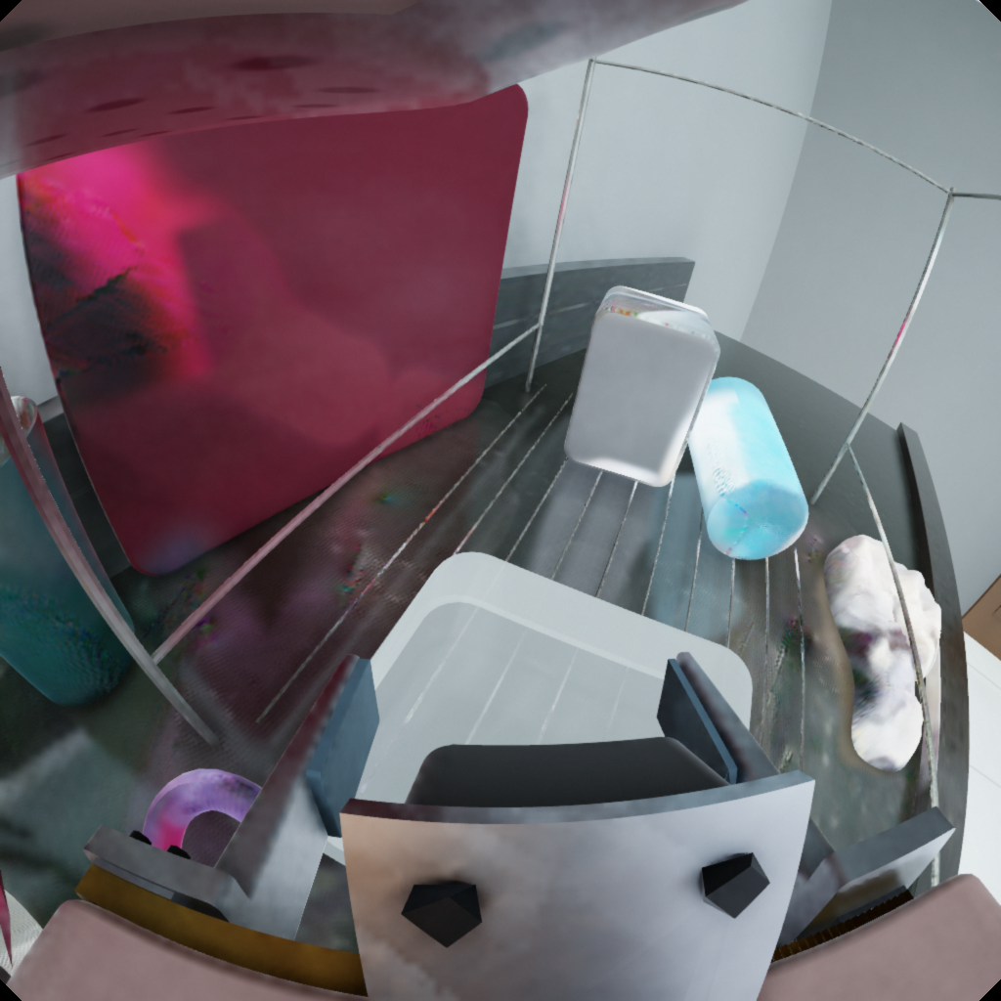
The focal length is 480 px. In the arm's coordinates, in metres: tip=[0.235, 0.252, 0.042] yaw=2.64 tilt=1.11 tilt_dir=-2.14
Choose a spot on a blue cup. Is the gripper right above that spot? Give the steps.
Blue cup: pixel (771, 507)
Where the gripper would land: (498, 743)
Gap right in the image ~ 0.181 m
Gap up in the image ~ 0.152 m
Image right, in the arm's axes = (cos(yaw), sin(yaw)) = (cos(2.64), sin(2.64)) = (-0.877, 0.481)
Image up, in the arm's axes = (-sin(yaw), cos(yaw)) = (-0.481, -0.877)
Move = gap right * image right + gap up * image up = 0.181 * (-0.877, 0.481) + 0.152 * (-0.481, -0.877) = (-0.232, -0.046) m
Goal = tip + move = (0.235, 0.252) + (-0.232, -0.046) = (0.003, 0.206) m
Length of the move = sqrt((-0.232)**2 + (-0.046)**2) = 0.237 m
Lined up (within 0.02 m)? 0.237 >= 0.02, so no
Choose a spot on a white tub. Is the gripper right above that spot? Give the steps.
White tub: pixel (651, 364)
Where the gripper would land: (498, 743)
Gap right in the image ~ 0.098 m
Gap up in the image ~ 0.236 m
Image right, in the arm's axes = (cos(yaw), sin(yaw)) = (cos(2.64), sin(2.64)) = (-0.877, 0.481)
Image up, in the arm's axes = (-sin(yaw), cos(yaw)) = (-0.481, -0.877)
Move = gap right * image right + gap up * image up = 0.098 * (-0.877, 0.481) + 0.236 * (-0.481, -0.877) = (-0.199, -0.160) m
Goal = tip + move = (0.235, 0.252) + (-0.199, -0.160) = (0.036, 0.092) m
Length of the move = sqrt((-0.199)**2 + (-0.160)**2) = 0.255 m
Lined up (within 0.02 m)? 0.255 >= 0.02, so no
